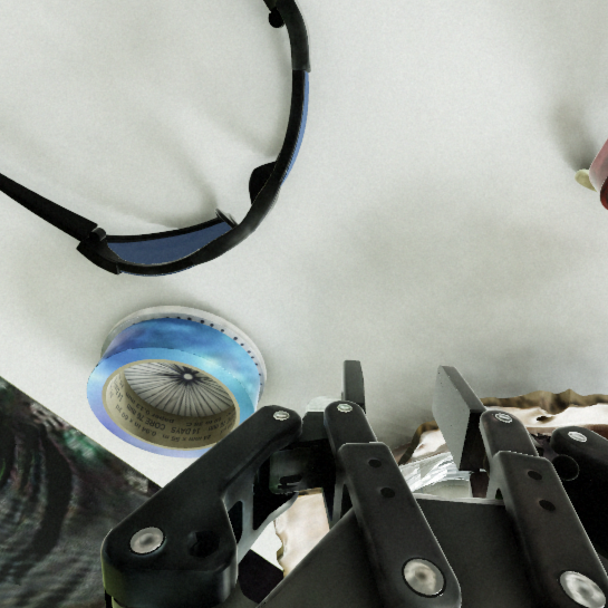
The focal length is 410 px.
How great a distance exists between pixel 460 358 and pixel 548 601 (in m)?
0.202

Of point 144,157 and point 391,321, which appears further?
point 391,321

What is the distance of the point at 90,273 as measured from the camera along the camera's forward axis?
9.02 inches

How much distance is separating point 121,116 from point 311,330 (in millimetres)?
145

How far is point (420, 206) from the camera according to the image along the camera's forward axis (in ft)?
0.647

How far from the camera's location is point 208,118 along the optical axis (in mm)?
179

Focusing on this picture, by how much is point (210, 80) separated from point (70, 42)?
5.5 centimetres

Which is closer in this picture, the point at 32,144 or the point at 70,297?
the point at 32,144

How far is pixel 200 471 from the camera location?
9.2 cm

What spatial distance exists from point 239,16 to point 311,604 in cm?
18.4

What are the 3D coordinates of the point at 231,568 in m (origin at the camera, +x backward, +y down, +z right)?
(-0.072, 0.046, -0.013)

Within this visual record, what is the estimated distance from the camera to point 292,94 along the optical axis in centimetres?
13.8

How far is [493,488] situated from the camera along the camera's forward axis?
9.7cm

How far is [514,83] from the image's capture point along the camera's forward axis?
0.164 metres

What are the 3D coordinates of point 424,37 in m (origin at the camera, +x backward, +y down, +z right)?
(-0.157, -0.104, 0.047)

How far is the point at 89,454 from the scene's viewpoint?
658mm

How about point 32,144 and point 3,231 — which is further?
point 3,231

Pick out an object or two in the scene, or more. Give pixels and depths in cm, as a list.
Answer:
- dark sunglasses [225, 237]: 16.9 cm
